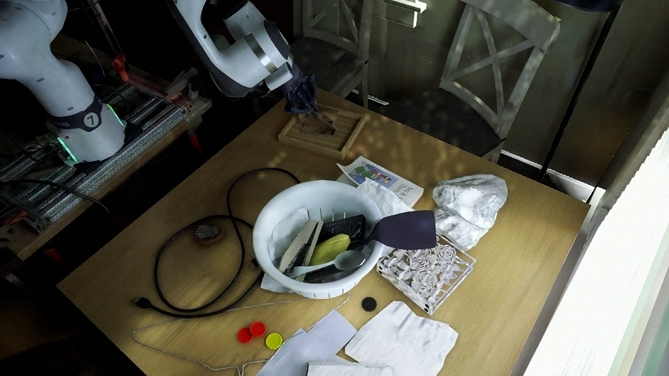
direct distance point (x=441, y=190)–the thin napkin at (x=400, y=335) (m) = 0.4
direct distance point (x=584, y=134)–the floor lamp at (x=573, y=4) (m) = 1.2
direct distance the chair at (x=470, y=131)–point (x=306, y=98) (m) = 0.7
direct distance the brown crumpled packet at (x=314, y=126)–the grey flat sheet at (x=333, y=328) (m) = 0.6
